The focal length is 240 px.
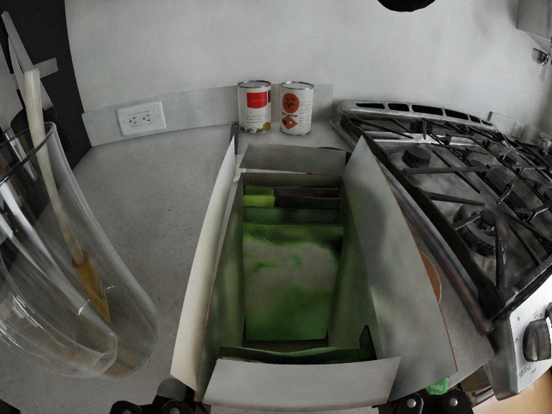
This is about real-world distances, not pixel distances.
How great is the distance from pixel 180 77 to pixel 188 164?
0.250m

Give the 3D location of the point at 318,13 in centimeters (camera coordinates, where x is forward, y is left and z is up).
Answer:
(44.4, -10.1, 46.4)

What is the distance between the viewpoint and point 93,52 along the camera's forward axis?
1.287 ft

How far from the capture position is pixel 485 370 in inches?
6.67

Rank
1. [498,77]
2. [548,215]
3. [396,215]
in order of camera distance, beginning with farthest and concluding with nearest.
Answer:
[498,77]
[548,215]
[396,215]

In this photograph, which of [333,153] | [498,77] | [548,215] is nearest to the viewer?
[333,153]

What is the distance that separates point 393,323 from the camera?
75 mm

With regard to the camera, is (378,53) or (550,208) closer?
(550,208)

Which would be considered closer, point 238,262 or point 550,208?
point 238,262

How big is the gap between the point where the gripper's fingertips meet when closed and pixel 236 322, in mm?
53

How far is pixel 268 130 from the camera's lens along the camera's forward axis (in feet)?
1.804

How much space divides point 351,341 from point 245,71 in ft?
1.919

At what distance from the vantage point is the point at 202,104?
536mm

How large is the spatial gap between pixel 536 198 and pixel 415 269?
2.728 feet

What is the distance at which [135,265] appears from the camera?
0.260m

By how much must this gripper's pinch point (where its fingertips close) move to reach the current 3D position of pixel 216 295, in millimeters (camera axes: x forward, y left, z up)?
(-10, 34, 21)

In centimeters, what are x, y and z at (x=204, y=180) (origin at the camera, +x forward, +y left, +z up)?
(39.5, 12.1, 4.4)

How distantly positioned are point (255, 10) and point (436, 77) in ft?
1.917

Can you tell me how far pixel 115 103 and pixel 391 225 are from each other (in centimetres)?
66.7

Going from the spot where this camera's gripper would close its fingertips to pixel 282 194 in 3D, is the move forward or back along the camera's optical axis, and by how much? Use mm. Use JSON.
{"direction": "forward", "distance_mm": 46}

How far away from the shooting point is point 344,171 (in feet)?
0.516

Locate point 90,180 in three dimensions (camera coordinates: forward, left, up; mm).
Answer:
(404, 390, 57)

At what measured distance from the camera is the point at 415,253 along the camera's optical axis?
0.074m

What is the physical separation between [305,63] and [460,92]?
0.591m

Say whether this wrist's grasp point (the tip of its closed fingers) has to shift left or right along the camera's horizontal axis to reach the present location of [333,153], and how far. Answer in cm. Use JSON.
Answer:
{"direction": "right", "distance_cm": 2.9}

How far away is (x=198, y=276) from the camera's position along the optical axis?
0.074 metres

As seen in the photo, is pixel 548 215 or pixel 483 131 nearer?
pixel 548 215
